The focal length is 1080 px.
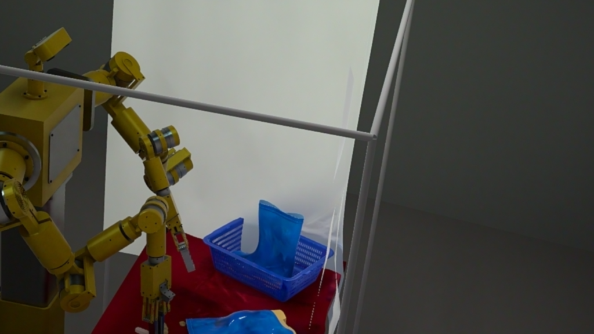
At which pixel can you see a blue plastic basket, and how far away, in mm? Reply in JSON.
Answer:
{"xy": [292, 283], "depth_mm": 3256}

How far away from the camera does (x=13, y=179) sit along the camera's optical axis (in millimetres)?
2531

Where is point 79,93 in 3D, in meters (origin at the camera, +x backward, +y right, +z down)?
(-3.012, -0.608, -0.205)

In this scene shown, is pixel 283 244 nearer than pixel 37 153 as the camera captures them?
No

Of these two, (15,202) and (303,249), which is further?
(303,249)

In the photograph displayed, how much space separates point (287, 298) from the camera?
3296 mm

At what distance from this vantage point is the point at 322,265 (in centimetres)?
340.0

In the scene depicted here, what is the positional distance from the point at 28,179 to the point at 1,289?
0.507m

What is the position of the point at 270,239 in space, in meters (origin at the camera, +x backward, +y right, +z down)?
(-3.306, -0.083, 0.221)

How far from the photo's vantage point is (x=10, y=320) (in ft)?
10.288

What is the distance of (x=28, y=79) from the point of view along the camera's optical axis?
9.440ft

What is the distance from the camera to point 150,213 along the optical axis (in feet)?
8.843

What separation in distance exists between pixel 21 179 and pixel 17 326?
2.165 ft

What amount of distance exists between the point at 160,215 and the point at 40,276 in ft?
1.836

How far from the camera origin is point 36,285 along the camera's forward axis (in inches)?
121.23

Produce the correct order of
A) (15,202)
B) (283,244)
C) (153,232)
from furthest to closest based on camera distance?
(283,244) > (153,232) > (15,202)

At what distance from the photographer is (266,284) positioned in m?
3.290

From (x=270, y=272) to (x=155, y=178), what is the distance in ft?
1.490
